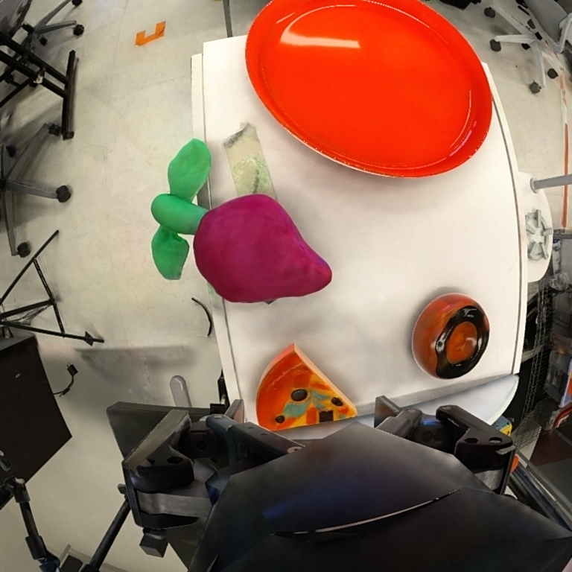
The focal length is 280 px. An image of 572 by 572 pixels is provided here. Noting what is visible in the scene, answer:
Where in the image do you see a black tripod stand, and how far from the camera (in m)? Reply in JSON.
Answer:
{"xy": [51, 299], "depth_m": 0.945}

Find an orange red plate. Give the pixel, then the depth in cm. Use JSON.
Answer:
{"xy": [404, 77], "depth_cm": 15.2}

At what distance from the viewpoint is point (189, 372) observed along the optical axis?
104.8 centimetres

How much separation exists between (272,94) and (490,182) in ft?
0.57

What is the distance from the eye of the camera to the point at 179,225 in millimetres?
149

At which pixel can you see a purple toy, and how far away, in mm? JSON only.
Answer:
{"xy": [248, 261], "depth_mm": 128}

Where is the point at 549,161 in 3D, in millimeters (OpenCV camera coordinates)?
(1424, -671, 925)

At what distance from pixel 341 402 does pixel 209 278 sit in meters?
0.12

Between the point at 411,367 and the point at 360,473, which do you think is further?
the point at 411,367

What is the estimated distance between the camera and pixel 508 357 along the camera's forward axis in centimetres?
18.7

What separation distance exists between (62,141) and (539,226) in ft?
6.08

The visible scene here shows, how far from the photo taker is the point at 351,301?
17.8cm

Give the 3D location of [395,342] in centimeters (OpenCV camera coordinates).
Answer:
(7.6, 3.9, 18.3)

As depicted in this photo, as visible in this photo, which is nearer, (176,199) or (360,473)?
(360,473)

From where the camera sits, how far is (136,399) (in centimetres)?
106.8

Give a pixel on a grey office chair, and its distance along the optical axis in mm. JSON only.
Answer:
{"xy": [10, 187], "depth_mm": 764}

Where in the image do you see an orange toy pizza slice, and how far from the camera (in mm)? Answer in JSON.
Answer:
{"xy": [293, 402], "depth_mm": 171}

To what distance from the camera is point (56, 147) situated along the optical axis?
2.963 feet

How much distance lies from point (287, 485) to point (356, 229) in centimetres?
15.6

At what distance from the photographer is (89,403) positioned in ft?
3.53

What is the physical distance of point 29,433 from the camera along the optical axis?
81.4 centimetres
